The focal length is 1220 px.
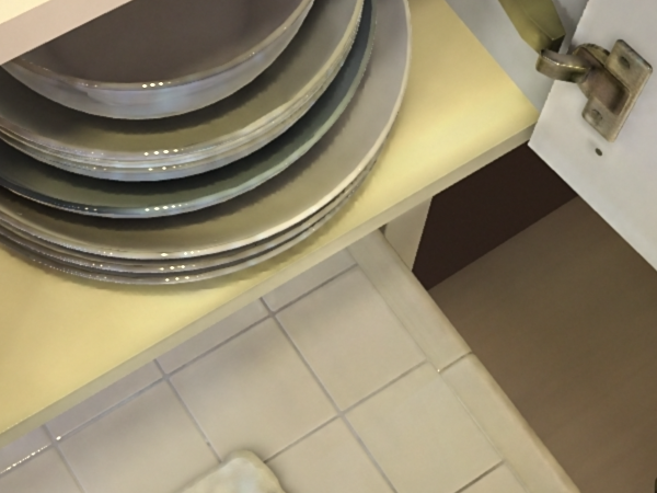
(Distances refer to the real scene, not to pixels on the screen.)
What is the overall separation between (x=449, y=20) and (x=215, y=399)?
0.51 metres

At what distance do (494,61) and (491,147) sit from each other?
5.3cm

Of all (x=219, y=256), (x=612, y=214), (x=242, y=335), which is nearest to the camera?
(x=219, y=256)

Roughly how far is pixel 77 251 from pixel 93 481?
53.3 centimetres

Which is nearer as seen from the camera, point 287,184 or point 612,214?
point 287,184

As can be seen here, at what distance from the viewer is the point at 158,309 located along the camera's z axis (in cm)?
58.3

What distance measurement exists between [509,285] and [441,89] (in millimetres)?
1540

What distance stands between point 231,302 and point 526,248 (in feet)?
5.40

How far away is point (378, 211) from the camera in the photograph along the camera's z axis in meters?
0.61

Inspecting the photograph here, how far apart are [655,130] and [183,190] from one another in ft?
0.71

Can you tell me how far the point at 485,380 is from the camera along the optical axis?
3.586ft

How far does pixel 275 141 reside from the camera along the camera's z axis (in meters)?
0.57

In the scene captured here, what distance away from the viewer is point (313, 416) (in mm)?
1073

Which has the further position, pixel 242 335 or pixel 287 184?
pixel 242 335

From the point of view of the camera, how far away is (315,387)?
42.69 inches

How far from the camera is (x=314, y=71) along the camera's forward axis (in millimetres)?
539

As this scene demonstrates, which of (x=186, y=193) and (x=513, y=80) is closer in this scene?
(x=186, y=193)

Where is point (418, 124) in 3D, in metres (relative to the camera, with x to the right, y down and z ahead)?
(0.047, -0.063, 0.636)

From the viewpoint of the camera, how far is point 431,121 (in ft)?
2.09

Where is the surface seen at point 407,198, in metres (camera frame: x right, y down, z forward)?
(0.040, -0.024, 0.620)

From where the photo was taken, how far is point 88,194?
553 mm

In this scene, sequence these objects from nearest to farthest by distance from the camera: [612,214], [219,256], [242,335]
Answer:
[219,256], [612,214], [242,335]

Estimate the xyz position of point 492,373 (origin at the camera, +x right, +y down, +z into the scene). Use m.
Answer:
(0.278, 0.214, 2.086)
